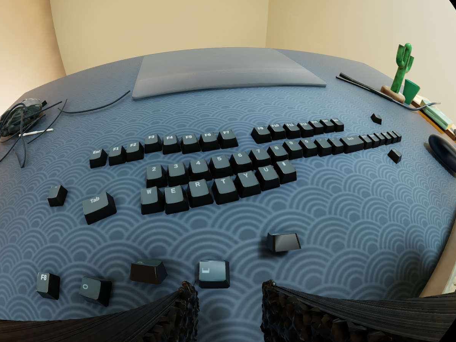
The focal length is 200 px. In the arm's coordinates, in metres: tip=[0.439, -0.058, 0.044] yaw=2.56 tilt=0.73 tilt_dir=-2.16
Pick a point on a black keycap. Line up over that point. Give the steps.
Black keycap: at (144, 271)
Spot straight below the gripper: (224, 308)
Error right in the image ~ -0.042 m
Error up in the image ~ 0.017 m
Image right, in the arm's axes = (cos(yaw), sin(yaw)) = (cos(2.56), sin(2.56)) = (-0.836, 0.549)
Image up, in the arm's axes = (-sin(yaw), cos(yaw)) = (-0.549, -0.836)
Move = error right * image right + error up * image up = -0.042 * (-0.836, 0.549) + 0.017 * (-0.549, -0.836) = (0.026, -0.037) m
New position = tip + move = (0.439, -0.058) + (0.026, -0.037) = (0.465, -0.095) m
Distance to move = sqrt(0.026**2 + (-0.037)**2) = 0.045 m
Lined up to begin with (within 0.02 m)? 0.045 >= 0.02, so no
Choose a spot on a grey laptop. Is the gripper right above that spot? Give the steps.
Grey laptop: at (274, 66)
Spot straight below the gripper: (224, 308)
Error right in the image ~ 0.119 m
Error up in the image ~ 0.393 m
Image right, in the arm's axes = (cos(yaw), sin(yaw)) = (cos(2.56), sin(2.56)) = (-0.836, 0.549)
Image up, in the arm's axes = (-sin(yaw), cos(yaw)) = (-0.549, -0.836)
Move = error right * image right + error up * image up = 0.119 * (-0.836, 0.549) + 0.393 * (-0.549, -0.836) = (-0.315, -0.263) m
New position = tip + move = (0.439, -0.058) + (-0.315, -0.263) = (0.124, -0.321) m
Distance to move = sqrt((-0.315)**2 + (-0.263)**2) = 0.410 m
Lined up (within 0.02 m)? 0.410 >= 0.02, so no
